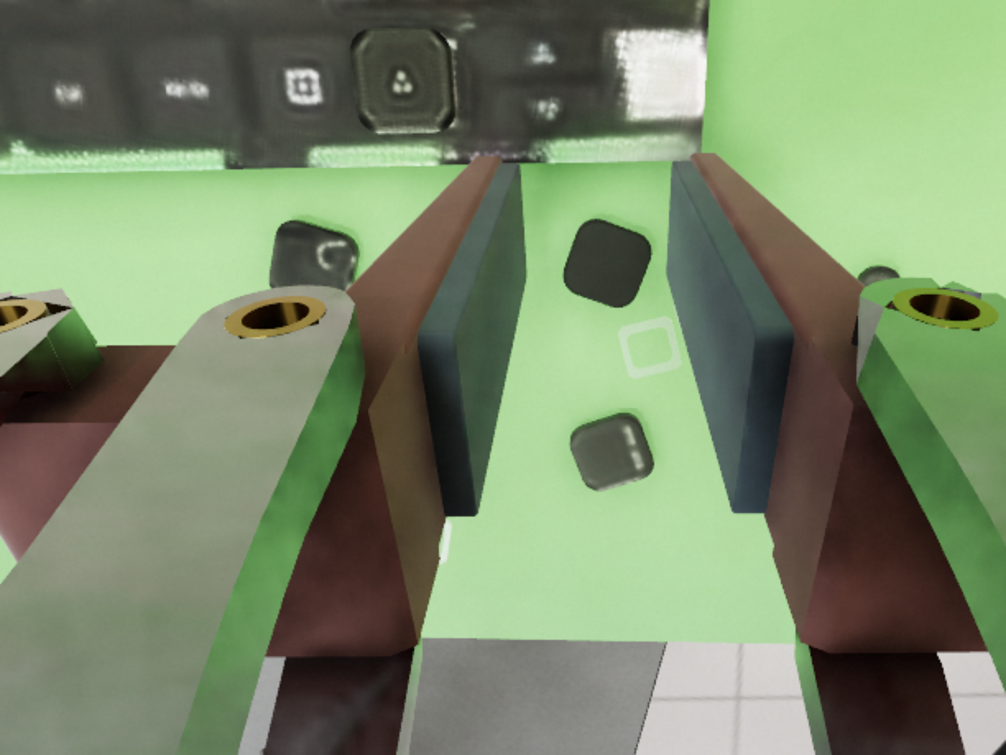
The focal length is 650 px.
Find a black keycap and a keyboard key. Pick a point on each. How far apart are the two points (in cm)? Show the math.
Black keycap: pixel (594, 254), depth ~ 12.5 cm
Keyboard key: pixel (416, 94), depth ~ 11.3 cm
Offset in the image plane ~ 4.0 cm
Depth offset = 12.5 - 11.3 = 1.2 cm
Distance = sqrt(offset in the image plane**2 + depth offset**2) = sqrt(4.0**2 + 1.2**2) = 4.2 cm
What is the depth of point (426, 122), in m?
0.114
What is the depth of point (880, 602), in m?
0.047
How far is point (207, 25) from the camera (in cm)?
11.2
